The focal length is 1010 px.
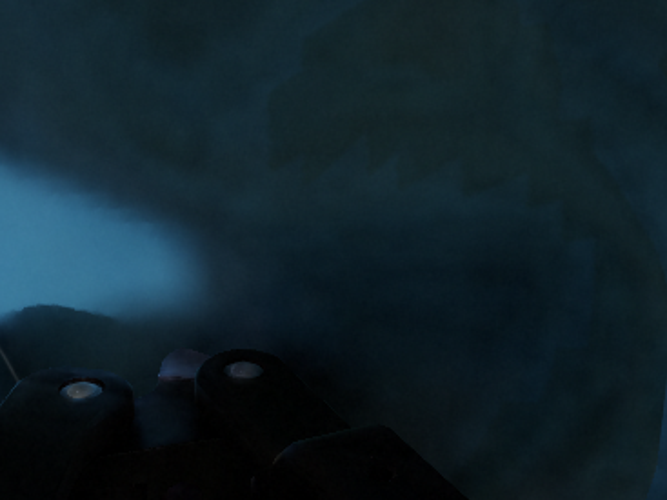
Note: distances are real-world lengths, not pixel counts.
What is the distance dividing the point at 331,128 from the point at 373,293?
0.019m

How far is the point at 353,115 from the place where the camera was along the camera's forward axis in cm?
10.0

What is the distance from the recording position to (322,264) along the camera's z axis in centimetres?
11.0

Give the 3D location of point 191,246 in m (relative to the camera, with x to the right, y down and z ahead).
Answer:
(-0.017, 0.000, 0.122)

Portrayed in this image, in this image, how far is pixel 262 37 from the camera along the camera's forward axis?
0.342ft

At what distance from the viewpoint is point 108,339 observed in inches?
5.63

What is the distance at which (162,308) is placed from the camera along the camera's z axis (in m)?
0.134

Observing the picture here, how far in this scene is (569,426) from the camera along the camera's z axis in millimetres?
101

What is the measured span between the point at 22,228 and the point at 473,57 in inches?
2.94

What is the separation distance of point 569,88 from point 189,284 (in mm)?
60

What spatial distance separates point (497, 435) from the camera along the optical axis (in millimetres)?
113

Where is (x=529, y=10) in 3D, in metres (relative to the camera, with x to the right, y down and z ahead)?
(0.017, -0.021, 0.087)

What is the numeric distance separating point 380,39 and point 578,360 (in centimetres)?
3.6

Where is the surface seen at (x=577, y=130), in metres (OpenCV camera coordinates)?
(0.020, -0.010, 0.085)

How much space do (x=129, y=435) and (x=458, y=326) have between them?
1.58 inches

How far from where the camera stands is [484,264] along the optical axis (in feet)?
0.316

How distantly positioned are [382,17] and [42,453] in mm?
55

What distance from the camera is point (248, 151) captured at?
11.0 cm
